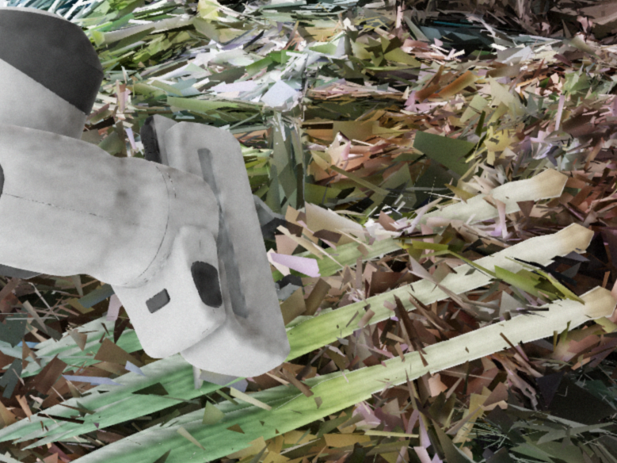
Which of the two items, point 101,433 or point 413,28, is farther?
point 413,28

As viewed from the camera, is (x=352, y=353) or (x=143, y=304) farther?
(x=352, y=353)

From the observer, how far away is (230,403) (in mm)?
733

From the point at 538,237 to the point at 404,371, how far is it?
150 millimetres

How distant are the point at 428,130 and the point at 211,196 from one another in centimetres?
27.4

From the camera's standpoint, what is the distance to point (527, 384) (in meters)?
0.683

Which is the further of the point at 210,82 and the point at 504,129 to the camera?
the point at 210,82

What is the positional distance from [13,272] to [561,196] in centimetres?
44.4

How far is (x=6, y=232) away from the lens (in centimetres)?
51.7

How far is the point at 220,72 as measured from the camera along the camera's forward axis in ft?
3.450

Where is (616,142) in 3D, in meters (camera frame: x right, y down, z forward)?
(0.278, -0.080, 0.795)

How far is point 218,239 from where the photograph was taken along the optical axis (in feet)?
2.097

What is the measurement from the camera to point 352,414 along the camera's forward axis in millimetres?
729

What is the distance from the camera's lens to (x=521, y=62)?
3.654 ft

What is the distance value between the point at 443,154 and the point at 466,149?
0.096 ft

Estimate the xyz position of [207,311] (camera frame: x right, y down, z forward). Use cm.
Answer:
(-6.5, 5.2, 58.8)

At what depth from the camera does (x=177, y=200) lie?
0.597 metres
